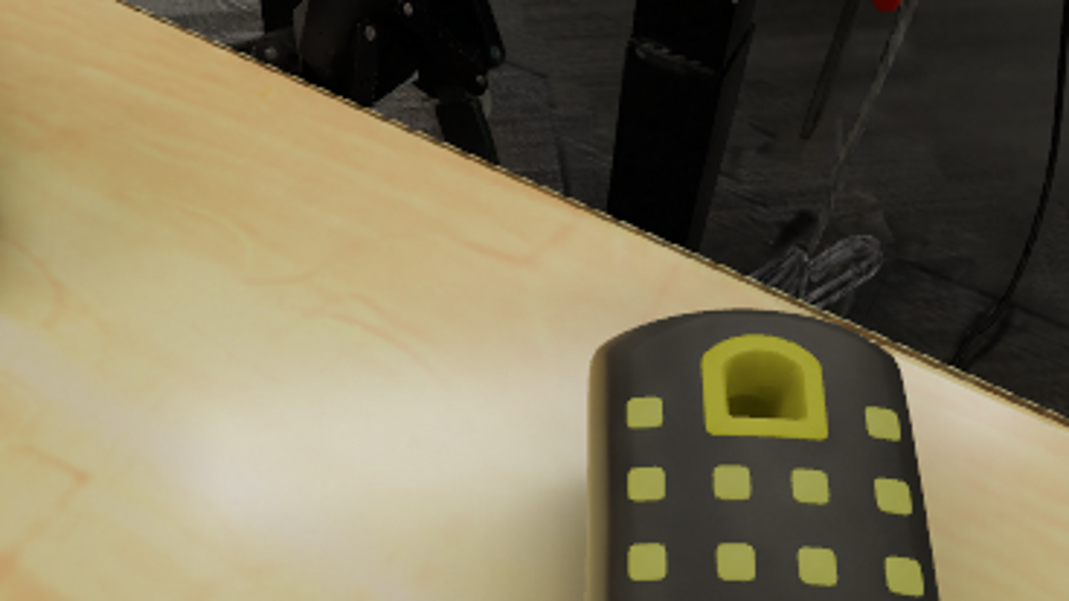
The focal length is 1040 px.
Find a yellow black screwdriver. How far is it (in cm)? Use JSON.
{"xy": [756, 477], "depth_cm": 8.4}
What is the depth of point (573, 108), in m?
1.335
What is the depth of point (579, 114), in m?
1.329
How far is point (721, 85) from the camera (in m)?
0.744
